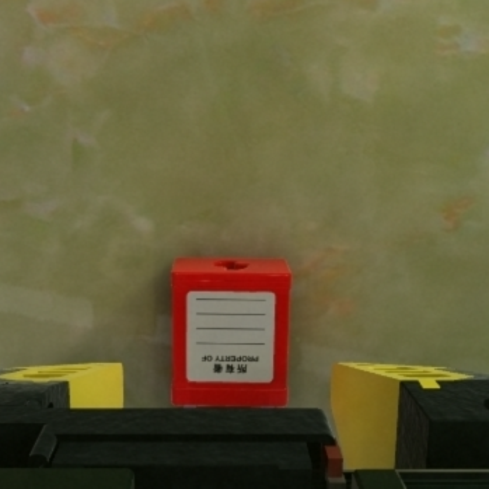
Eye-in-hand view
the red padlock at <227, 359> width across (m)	0.037
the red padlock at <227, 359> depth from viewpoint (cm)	20.0
